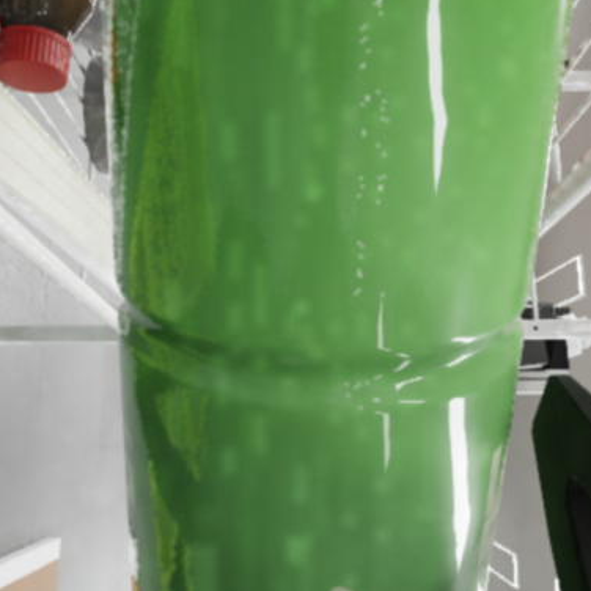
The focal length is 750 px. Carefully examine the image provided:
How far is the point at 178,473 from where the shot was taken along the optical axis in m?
0.095

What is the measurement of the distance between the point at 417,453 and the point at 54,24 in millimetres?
286

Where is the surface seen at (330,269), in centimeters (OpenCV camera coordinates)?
(0.4, -0.3, 7.8)

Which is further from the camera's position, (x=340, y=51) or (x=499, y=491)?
(x=499, y=491)

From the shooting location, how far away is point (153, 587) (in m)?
0.107

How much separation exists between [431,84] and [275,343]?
1.23 inches

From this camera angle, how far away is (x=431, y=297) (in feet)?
0.267

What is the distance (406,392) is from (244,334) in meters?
0.020

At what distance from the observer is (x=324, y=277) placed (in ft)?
0.257

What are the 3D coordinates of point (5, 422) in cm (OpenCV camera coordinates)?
(-52.1, 22.6, 135.1)

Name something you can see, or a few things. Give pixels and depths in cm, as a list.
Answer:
- off-white strip (36, 164): 38.8 cm

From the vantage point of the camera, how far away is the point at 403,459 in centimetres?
8.9

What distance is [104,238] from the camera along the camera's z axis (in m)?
0.531

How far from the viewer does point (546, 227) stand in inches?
14.58

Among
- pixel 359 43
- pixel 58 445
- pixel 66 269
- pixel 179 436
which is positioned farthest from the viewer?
pixel 58 445

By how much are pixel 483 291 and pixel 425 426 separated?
17mm

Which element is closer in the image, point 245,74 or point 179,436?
point 245,74

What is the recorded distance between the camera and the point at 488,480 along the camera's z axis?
0.100m
